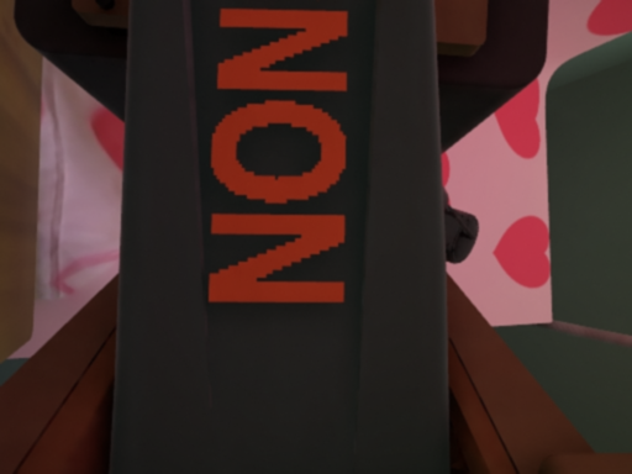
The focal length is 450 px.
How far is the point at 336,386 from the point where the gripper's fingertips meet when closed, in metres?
0.028

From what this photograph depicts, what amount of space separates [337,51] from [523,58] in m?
0.096

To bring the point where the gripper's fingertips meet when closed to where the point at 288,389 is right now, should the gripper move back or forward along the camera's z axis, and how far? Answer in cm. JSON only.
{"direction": "back", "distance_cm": 2.7}

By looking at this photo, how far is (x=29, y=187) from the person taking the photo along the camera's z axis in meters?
0.600

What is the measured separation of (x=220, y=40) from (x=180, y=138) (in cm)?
1.1

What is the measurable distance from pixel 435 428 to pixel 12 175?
624 mm

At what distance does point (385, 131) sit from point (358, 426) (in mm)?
26

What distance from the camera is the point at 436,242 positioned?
40 millimetres

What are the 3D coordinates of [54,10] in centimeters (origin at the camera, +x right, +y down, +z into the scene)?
(-6.7, -5.8, 11.4)

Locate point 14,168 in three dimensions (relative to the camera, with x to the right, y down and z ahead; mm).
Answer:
(-362, -82, 536)

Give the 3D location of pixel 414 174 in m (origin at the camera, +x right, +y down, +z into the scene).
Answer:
(0.009, -0.006, 0.040)

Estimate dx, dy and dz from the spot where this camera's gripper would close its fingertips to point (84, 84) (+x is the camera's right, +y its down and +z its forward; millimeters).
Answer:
(-66, -57, 71)

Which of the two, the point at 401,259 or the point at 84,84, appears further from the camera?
the point at 84,84

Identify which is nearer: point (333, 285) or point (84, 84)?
point (333, 285)

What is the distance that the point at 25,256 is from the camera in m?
0.589

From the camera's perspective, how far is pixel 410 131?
0.132 ft

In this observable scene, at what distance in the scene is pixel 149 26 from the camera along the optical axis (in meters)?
0.040

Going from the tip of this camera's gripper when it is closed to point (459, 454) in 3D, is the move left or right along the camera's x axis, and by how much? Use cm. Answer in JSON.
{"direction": "right", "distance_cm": 1.6}

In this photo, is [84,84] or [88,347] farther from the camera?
[84,84]

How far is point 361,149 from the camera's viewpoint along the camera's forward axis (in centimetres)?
4.2

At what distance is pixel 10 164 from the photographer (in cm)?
52.2

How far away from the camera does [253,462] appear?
3.7 cm

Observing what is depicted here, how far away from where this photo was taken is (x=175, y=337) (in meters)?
0.038

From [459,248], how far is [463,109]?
17.08 inches
